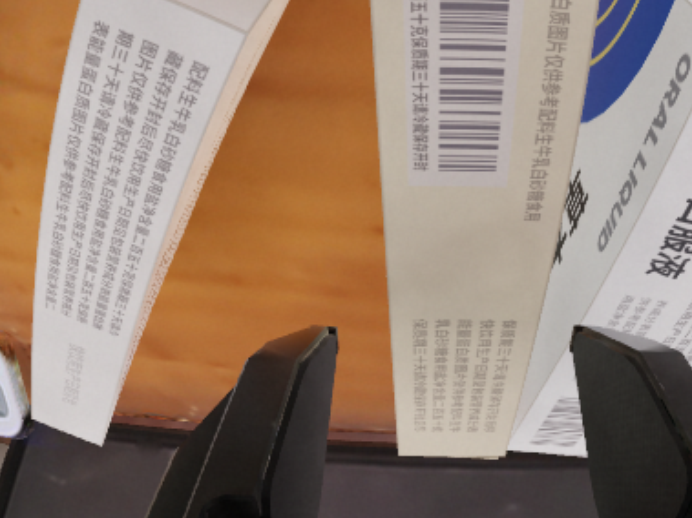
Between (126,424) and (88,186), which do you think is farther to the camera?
(126,424)

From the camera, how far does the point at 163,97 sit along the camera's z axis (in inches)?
3.32

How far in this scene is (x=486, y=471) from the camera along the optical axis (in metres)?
0.33

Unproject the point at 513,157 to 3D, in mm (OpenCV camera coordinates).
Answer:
(26, -16, 89)

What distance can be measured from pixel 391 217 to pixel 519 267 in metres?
0.03

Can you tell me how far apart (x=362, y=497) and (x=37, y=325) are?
0.25 m

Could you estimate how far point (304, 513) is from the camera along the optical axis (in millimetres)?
75

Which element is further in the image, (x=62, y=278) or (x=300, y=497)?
(x=62, y=278)

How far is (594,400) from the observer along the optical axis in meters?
0.09

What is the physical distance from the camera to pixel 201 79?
0.268ft

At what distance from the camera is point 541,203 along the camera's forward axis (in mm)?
95

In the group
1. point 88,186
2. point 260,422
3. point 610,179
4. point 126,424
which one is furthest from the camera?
point 126,424

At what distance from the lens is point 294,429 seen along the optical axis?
71 millimetres

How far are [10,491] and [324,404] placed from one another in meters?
0.37

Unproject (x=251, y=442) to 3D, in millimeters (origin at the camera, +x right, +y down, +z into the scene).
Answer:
(-11, 20, 63)

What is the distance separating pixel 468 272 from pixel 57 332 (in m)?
0.10

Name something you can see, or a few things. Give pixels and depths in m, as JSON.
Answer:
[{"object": "cream medicine box", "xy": [490, 55], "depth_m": 0.078}, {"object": "thin white medicine box", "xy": [106, 194], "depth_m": 0.099}]

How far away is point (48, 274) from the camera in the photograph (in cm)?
11.6
